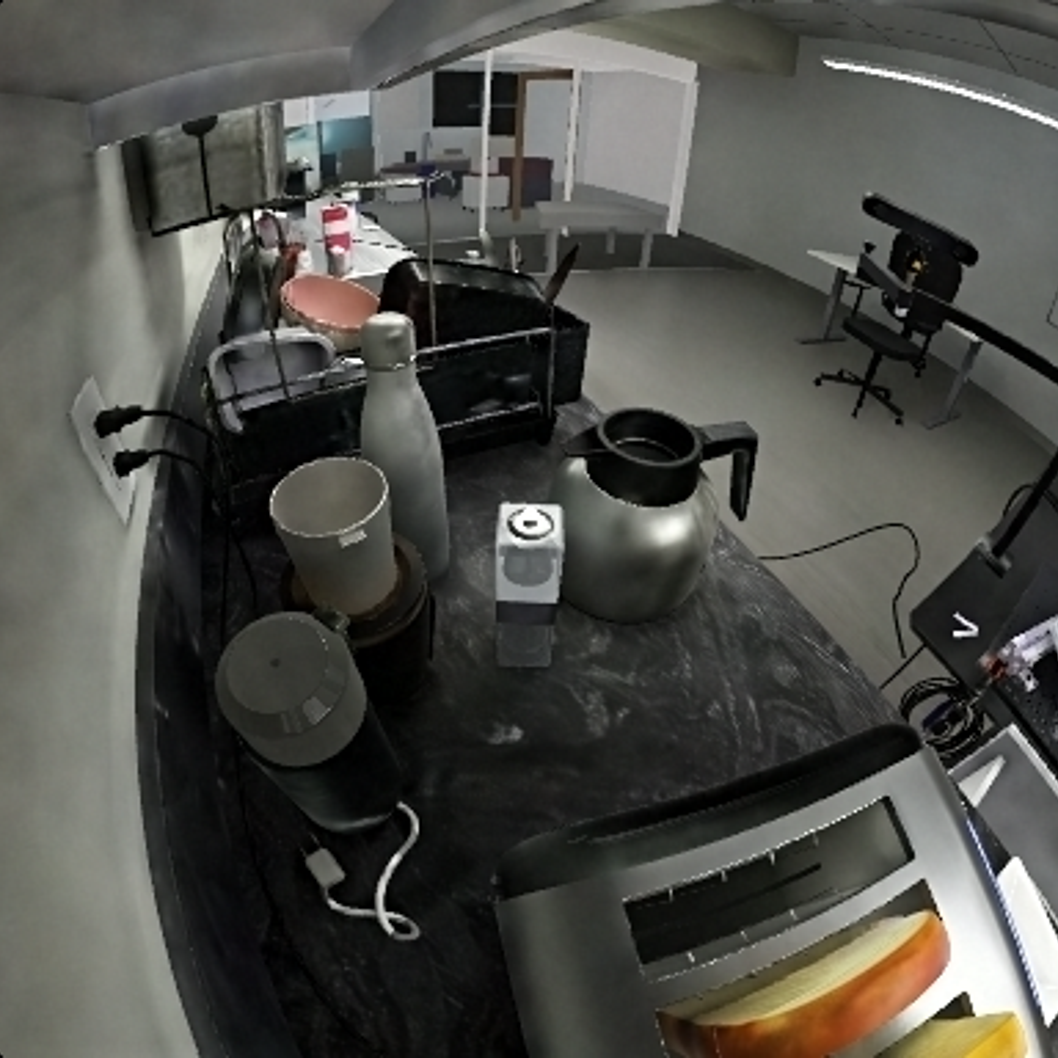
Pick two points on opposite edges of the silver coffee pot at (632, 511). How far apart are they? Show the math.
True size ≈ 20.2 cm
Edges: (627, 625), (662, 410)
Apparent size = √((662 − 627)² + (625 − 410)²) = 218 px
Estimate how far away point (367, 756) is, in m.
0.28
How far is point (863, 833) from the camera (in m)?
0.20
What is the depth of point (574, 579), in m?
0.47
